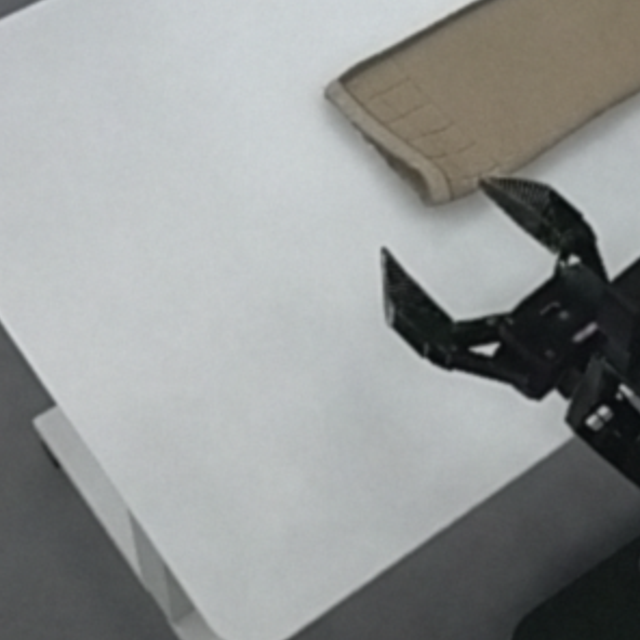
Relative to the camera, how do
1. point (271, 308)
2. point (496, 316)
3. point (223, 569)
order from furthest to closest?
point (271, 308) → point (223, 569) → point (496, 316)

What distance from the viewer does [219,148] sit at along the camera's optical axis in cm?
124.7

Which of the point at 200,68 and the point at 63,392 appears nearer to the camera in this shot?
the point at 63,392

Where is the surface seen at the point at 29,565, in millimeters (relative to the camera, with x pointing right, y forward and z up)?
(-362, 1900, -305)

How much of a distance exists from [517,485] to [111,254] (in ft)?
3.01

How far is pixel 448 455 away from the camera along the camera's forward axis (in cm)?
111.5

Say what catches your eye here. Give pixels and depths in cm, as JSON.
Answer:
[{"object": "long tan slab", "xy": [539, 72], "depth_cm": 128.6}]

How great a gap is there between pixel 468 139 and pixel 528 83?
0.283ft

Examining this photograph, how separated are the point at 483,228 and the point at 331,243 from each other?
126 mm

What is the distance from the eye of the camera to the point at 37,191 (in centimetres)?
122.0

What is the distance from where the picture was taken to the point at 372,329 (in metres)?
1.17

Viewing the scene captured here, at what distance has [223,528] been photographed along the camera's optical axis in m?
1.08

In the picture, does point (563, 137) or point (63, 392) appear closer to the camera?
point (63, 392)

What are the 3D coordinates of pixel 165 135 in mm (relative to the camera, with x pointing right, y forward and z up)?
(-131, 1252, 156)

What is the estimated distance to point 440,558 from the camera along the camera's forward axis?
1.91 meters

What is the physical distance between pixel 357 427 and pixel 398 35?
388mm

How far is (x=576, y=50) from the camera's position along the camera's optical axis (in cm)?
129.9

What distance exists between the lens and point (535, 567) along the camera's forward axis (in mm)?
1903
